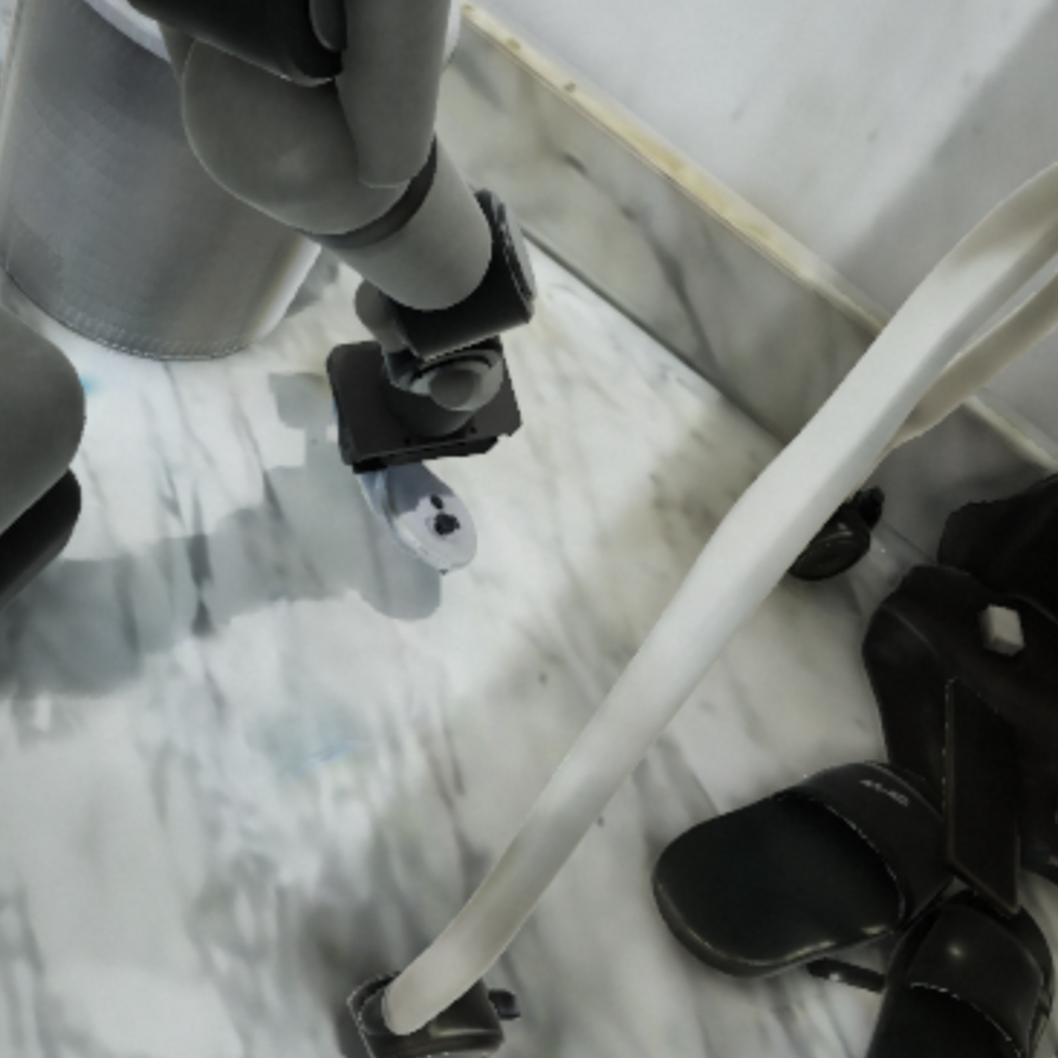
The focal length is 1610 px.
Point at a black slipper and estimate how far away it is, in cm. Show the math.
Pixel: (802, 862)
Opposite edges: (774, 793), (838, 953)
Apparent size = √((838 - 774)² + (953 - 793)²) = 172 px
Actual size ≈ 10.9 cm
Depth = focal length · actual size / apparent size = 1610 · 10.9 / 172 = 102.0 cm
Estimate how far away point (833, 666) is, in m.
1.133
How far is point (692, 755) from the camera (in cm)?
103.8
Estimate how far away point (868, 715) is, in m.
1.119
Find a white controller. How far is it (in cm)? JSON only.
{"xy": [435, 513], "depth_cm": 95.6}
